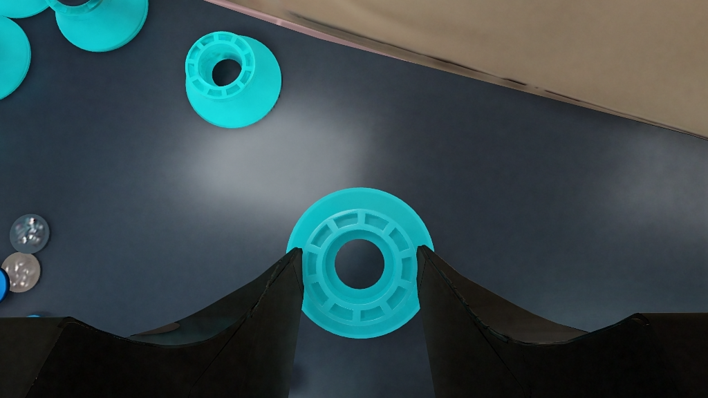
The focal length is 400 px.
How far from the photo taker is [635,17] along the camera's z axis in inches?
7.14

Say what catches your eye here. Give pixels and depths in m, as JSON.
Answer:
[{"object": "translucent grey disc", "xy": [34, 231], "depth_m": 0.257}]

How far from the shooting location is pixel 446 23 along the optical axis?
0.756 ft

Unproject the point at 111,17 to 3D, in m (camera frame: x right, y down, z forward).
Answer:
(-0.154, -0.115, 0.257)

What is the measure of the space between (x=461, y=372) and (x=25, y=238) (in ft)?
0.940

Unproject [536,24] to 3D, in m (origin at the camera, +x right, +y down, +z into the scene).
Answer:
(0.093, -0.089, 0.207)

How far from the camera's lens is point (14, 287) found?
0.833ft

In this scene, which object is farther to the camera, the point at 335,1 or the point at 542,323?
the point at 335,1

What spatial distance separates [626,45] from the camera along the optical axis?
0.200 m

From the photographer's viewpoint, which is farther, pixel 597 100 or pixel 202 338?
pixel 597 100

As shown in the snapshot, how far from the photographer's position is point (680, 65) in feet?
0.657

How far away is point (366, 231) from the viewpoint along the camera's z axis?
15.8 centimetres

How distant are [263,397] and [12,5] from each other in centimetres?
31.9

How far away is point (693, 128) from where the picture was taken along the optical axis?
0.249 metres

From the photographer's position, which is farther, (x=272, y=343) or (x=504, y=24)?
(x=504, y=24)

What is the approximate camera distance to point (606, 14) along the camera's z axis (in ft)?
0.608

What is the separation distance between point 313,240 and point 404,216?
0.129 ft

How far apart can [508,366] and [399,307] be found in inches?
3.23
